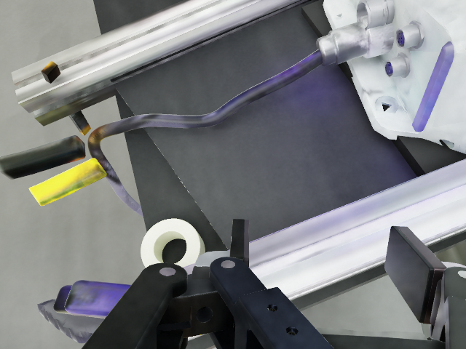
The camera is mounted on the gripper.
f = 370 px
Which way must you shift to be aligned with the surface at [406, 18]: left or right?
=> Right.
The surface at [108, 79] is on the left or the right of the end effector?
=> Left.
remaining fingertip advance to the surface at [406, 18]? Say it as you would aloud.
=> Twelve centimetres.
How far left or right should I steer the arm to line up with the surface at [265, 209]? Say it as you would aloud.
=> Left by two centimetres.
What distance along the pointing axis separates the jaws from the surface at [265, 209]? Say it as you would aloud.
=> Ten centimetres.
